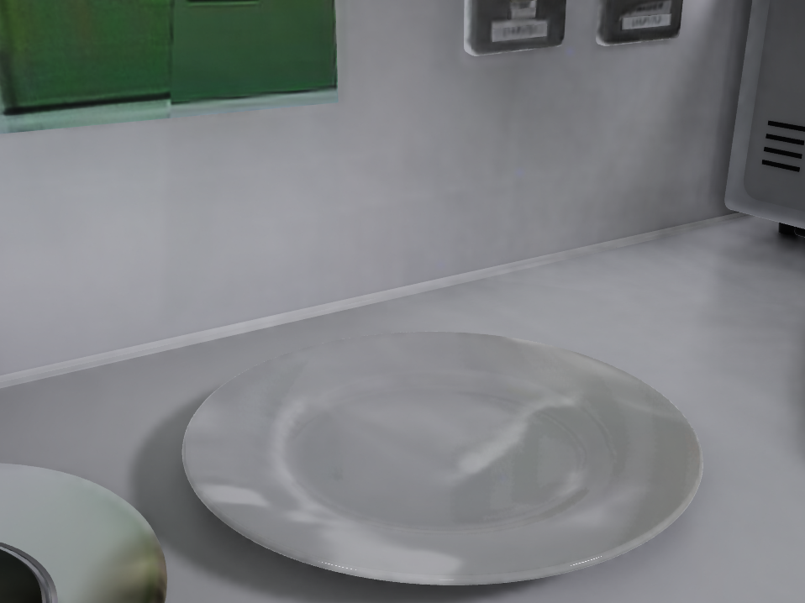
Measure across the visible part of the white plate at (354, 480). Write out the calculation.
True size: about 22.8 cm
Edges: (182, 458), (702, 458)
Apparent size = 702 - 182 = 520 px
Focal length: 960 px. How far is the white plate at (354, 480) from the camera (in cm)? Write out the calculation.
Distance = focal length * true size / apparent size = 960 * 22.8 / 520 = 42.1 cm
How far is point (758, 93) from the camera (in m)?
0.775
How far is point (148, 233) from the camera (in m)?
0.563
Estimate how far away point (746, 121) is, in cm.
79.1
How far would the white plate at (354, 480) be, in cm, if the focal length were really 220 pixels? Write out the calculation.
Distance = focal length * true size / apparent size = 220 * 22.8 / 520 = 9.6 cm
